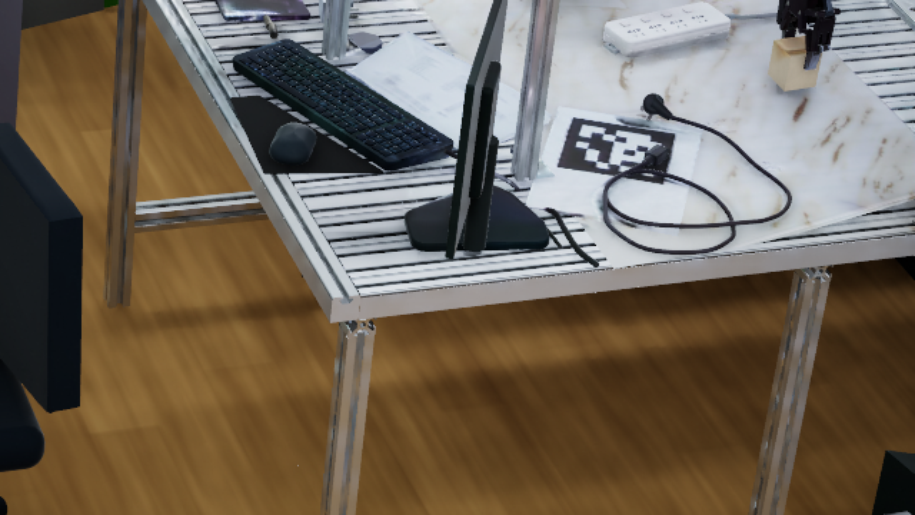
<question>Judging from the image, how far is the computer mouse @ column 300, row 142 from the white power strip @ column 679, row 33?
[A] 0.6 feet
[B] 1.5 feet
[C] 2.4 feet
[D] 0.9 feet</question>
<answer>C</answer>
<question>Exceeds 0.08 feet in width: the computer mouse @ column 300, row 142?
[A] No
[B] Yes</question>
<answer>B</answer>
<question>How far away from the viewer does the computer mouse @ column 300, row 142 sit?
[A] 14.4 feet
[B] 7.0 feet
[C] 29.4 feet
[D] 60.1 feet</question>
<answer>A</answer>
